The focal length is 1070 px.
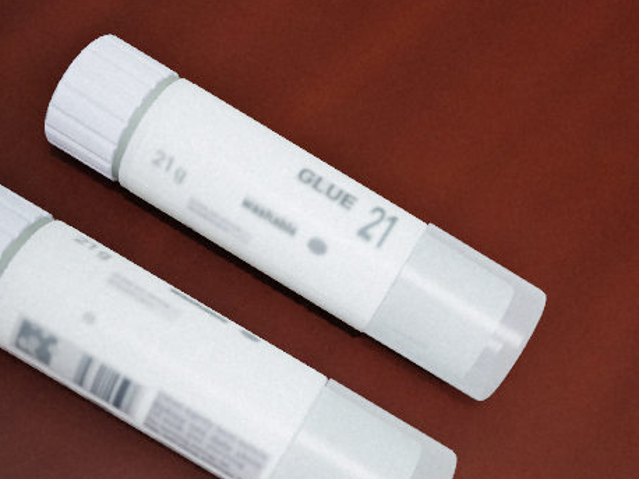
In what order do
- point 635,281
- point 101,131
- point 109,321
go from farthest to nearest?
point 635,281 > point 101,131 > point 109,321

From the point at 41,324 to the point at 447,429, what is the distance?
77 millimetres

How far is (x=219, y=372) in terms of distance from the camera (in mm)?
173

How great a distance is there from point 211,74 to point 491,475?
101mm

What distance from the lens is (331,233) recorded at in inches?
7.48

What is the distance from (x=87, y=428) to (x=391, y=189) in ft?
0.260

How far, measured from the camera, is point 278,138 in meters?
0.199

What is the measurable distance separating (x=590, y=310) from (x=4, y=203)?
0.117 metres

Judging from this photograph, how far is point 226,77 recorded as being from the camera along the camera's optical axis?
229 millimetres

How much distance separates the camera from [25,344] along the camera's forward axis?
0.578 feet

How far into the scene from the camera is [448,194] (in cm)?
22.6

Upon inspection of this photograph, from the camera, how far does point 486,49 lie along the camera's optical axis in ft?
0.811

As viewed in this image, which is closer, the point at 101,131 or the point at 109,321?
the point at 109,321

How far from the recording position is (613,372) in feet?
0.703

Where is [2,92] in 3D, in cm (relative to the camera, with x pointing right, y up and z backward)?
(-6.3, 2.9, -21.6)

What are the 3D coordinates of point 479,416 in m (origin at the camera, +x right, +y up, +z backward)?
(0.031, -0.034, -0.204)

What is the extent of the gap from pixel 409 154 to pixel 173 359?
0.080 meters

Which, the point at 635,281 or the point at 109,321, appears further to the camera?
the point at 635,281

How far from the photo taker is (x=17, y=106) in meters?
0.216

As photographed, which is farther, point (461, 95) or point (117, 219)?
point (461, 95)

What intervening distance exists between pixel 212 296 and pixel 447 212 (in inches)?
2.11

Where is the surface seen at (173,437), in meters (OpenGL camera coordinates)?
(-0.024, -0.032, -0.175)

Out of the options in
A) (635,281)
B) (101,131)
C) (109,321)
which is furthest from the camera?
(635,281)
